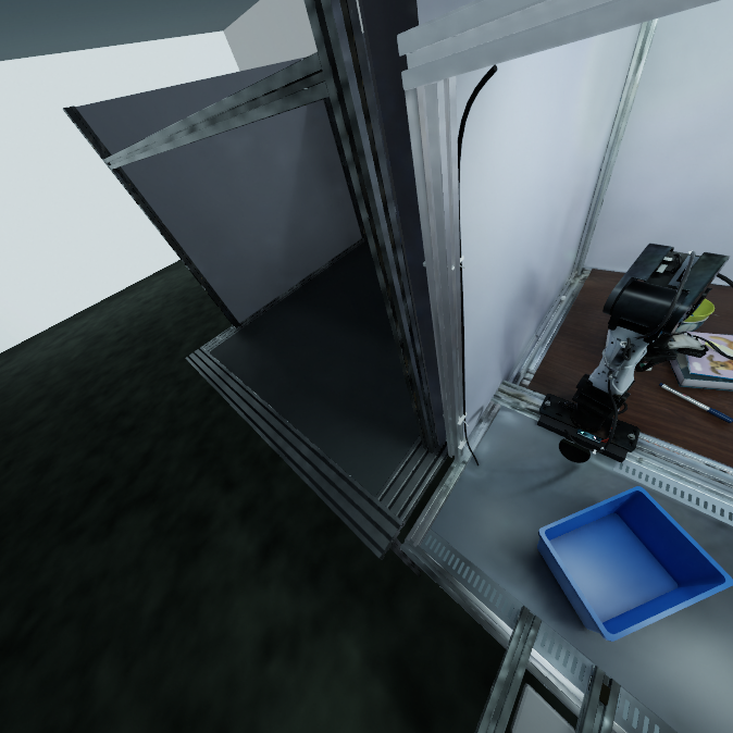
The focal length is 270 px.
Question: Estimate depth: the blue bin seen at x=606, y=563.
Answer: Approx. 51.9 cm

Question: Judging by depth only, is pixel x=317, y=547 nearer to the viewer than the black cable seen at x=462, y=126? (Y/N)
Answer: N

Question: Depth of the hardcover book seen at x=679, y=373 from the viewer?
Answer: Approx. 68.0 cm

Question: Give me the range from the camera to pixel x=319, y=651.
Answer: Approx. 115.9 cm

